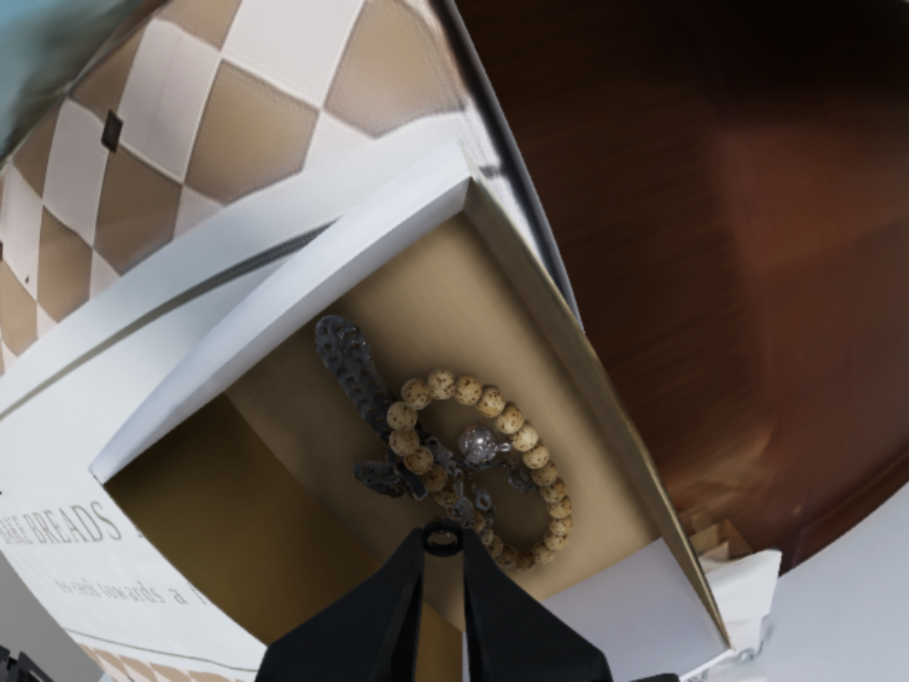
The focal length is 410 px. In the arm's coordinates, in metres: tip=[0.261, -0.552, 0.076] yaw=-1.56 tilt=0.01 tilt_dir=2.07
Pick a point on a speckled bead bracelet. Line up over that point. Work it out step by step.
Speckled bead bracelet: at (404, 435)
Where the gripper would land: (445, 491)
Offset right in the image ≈ -0.013 m
Offset up in the image ≈ 0.033 m
Image right, in the arm's axes = (cos(yaw), sin(yaw)) = (cos(-1.56), sin(-1.56)) = (0.011, -1.000)
Image up, in the arm's axes = (-sin(yaw), cos(yaw)) = (1.000, 0.011)
Move = offset right × image right + offset up × image up = -0.013 × (0.011, -1.000) + 0.033 × (1.000, 0.011) = (0.033, 0.013) m
Goal = tip + move = (0.261, -0.552) + (0.033, 0.013) = (0.294, -0.539) m
Distance to move = √(0.033² + 0.013²) = 0.035 m
Already lined up (within 0.02 m)? 0.035 ≥ 0.02, so no
